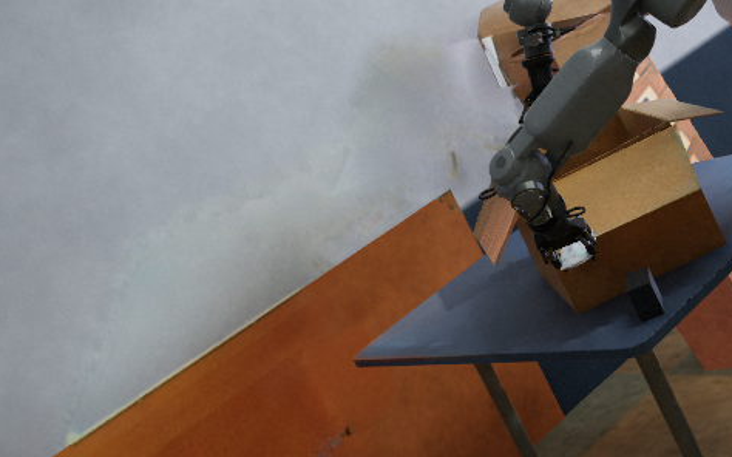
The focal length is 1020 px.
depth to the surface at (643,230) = 2.1 m
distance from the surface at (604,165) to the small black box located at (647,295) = 0.3 m
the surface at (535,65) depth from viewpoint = 2.1 m
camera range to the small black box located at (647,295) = 1.9 m
